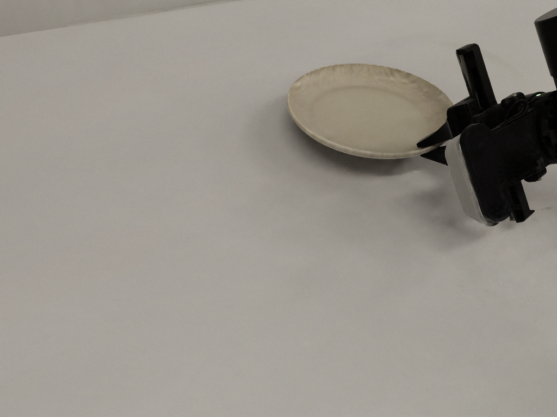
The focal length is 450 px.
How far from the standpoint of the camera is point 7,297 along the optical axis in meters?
0.408

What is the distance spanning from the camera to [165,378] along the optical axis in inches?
14.20

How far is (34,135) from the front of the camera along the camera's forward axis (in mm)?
557

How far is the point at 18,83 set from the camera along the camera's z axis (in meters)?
0.630

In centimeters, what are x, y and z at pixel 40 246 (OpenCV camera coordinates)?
(-23.3, 3.8, 44.5)

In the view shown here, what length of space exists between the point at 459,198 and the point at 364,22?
493 millimetres

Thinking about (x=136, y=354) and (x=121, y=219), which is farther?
(x=121, y=219)

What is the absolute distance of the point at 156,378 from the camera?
361 millimetres

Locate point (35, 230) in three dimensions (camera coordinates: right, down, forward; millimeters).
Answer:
(-245, 22, 459)

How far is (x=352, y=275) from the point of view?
428 mm

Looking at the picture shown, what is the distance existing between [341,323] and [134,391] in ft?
0.580

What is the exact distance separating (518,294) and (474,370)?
94mm

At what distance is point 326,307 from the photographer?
1.328 ft

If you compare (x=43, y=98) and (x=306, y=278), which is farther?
(x=43, y=98)

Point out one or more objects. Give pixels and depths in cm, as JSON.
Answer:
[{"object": "beige plate", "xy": [353, 114], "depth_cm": 53.6}]

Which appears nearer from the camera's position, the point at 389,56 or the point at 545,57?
the point at 545,57

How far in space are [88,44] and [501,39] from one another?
65.3 cm

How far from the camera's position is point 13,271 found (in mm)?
426
